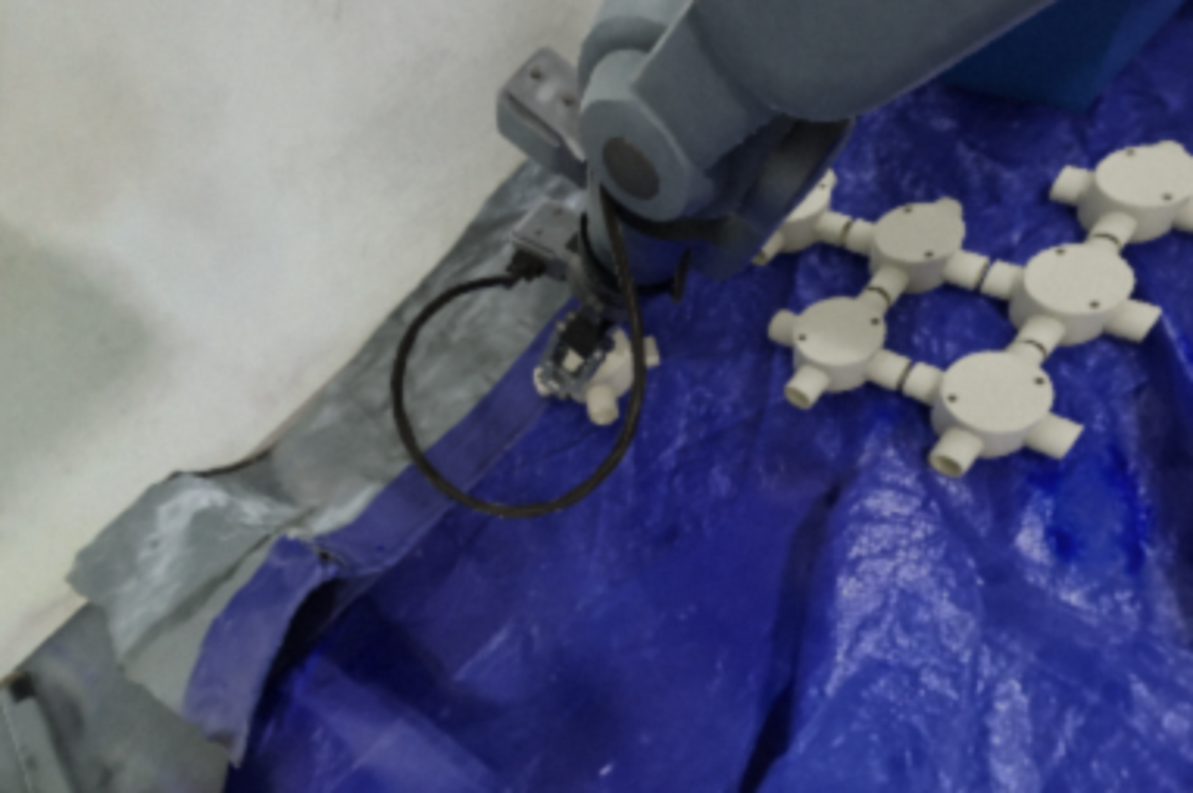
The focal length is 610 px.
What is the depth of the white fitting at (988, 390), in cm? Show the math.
Physical size ≈ 7.2 cm
Edges: (981, 353), (1002, 455)
Apparent size = √((1002 − 981)² + (455 − 353)²) = 104 px
Depth = focal length × physical size / apparent size = 610 × 7.2 / 104 = 42.2 cm
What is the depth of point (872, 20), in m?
0.138
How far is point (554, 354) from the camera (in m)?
0.448
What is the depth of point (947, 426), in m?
0.426
